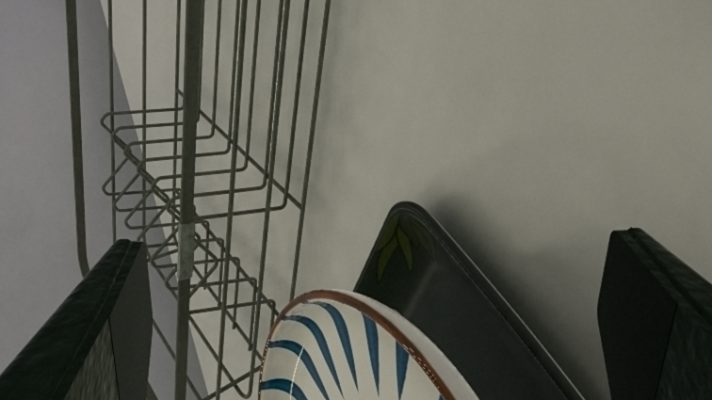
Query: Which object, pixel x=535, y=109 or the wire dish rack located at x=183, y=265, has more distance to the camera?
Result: wire dish rack located at x=183, y=265
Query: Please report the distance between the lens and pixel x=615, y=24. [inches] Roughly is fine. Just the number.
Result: 12
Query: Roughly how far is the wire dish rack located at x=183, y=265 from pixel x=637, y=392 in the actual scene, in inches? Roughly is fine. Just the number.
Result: 16
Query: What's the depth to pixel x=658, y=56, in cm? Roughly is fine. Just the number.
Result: 28
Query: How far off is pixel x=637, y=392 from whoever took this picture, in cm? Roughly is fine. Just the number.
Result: 8
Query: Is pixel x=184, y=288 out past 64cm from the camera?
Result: No
